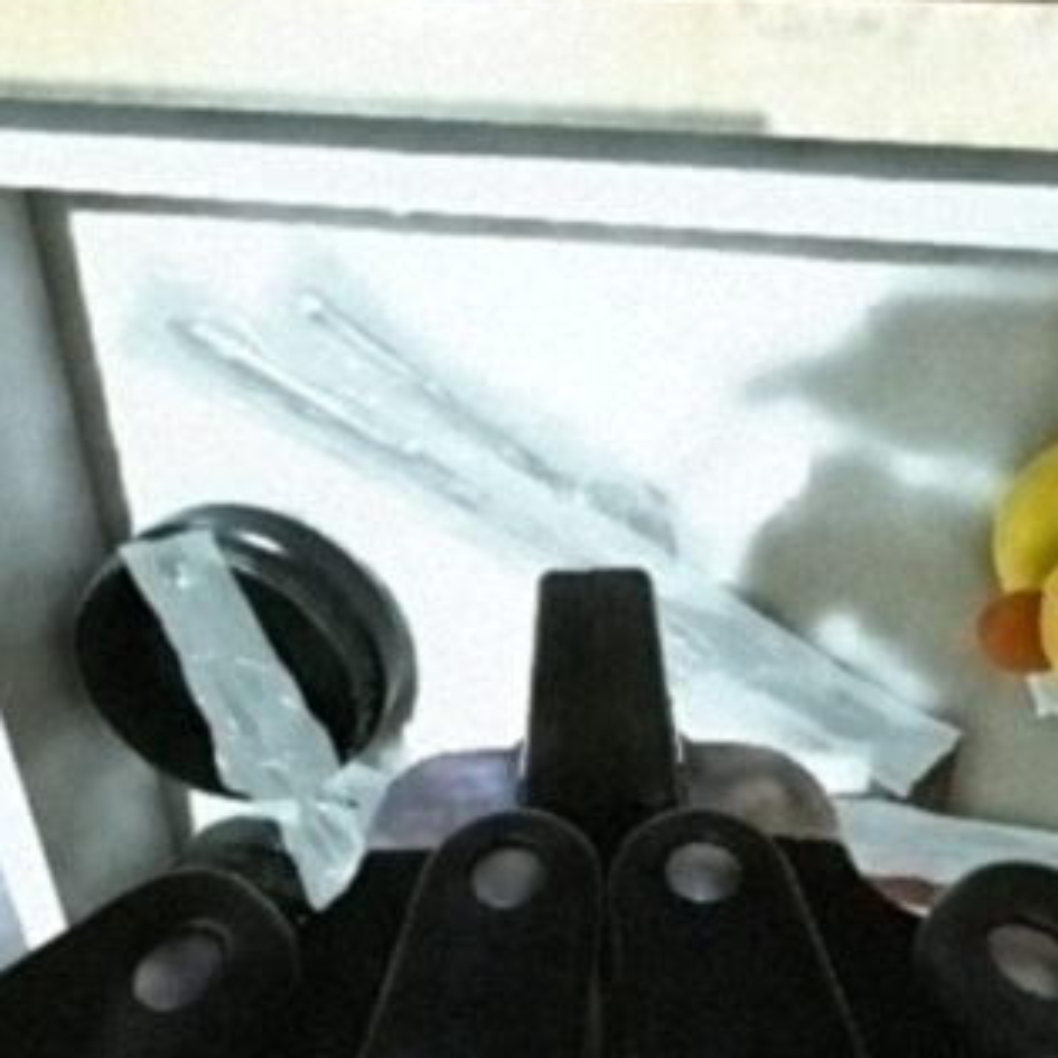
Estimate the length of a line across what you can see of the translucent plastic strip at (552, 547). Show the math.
Physical span ≈ 26.5 cm
Edges: (120, 299), (931, 765)
Span in the image = √((931 − 120)² + (765 − 299)²) = 935 px
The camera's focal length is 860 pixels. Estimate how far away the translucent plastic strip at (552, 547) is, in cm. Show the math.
Distance from the camera = focal length × physical span ÷ span in the image = 860 × 26.5 ÷ 935 = 24.4 cm
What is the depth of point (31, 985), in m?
0.048
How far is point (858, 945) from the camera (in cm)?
5.6
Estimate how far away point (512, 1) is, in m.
0.120
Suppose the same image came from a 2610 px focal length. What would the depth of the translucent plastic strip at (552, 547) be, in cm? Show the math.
Distance from the camera = focal length × physical span ÷ span in the image = 2610 × 26.5 ÷ 935 = 74.0 cm
